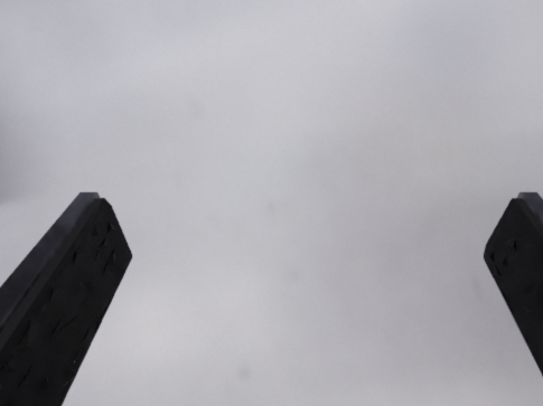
end effector tip to point [25, 58] distance:
224 mm
fingertip plane to point [417, 341]:
26 mm
point [417, 341] left or right of hand:
Right
